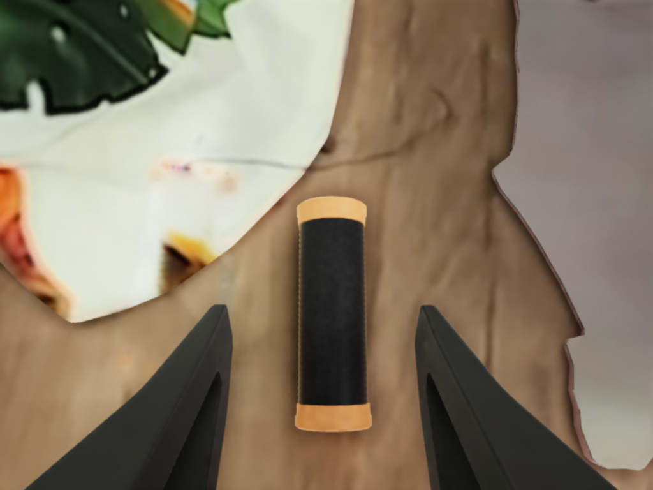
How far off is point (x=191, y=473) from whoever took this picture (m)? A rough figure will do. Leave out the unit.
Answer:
0.10
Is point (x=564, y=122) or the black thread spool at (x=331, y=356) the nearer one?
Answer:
black thread spool at (x=331, y=356)
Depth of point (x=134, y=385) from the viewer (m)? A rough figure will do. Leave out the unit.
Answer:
0.14
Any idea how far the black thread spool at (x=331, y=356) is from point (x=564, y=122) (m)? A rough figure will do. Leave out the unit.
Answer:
0.10
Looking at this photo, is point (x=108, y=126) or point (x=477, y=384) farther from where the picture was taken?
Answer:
point (x=108, y=126)
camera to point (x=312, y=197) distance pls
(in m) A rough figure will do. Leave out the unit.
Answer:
0.15
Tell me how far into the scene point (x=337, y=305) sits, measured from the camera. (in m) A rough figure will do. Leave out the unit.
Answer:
0.12
